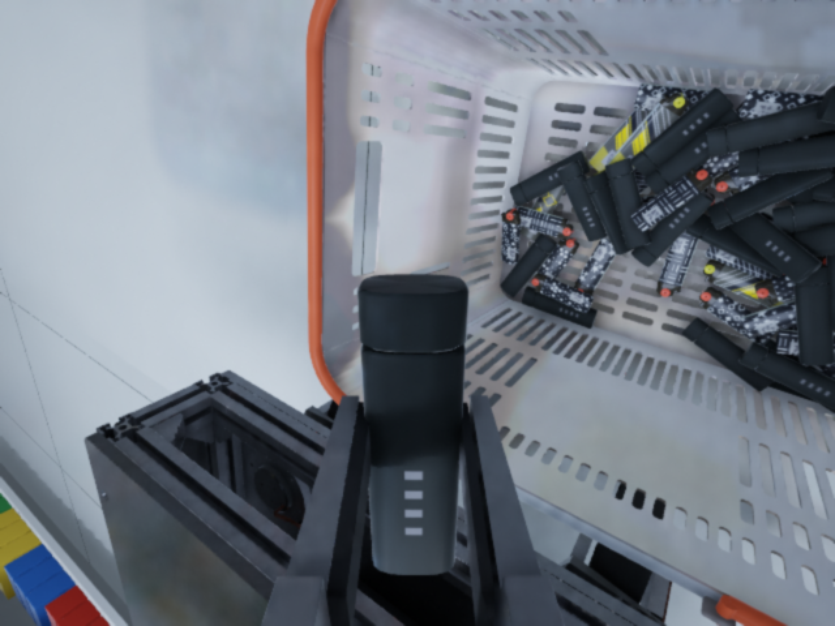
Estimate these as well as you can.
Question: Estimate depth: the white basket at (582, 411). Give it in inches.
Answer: roughly 15.8 inches

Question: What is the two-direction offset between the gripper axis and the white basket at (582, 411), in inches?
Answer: right: 5.6 inches, then down: 7.5 inches

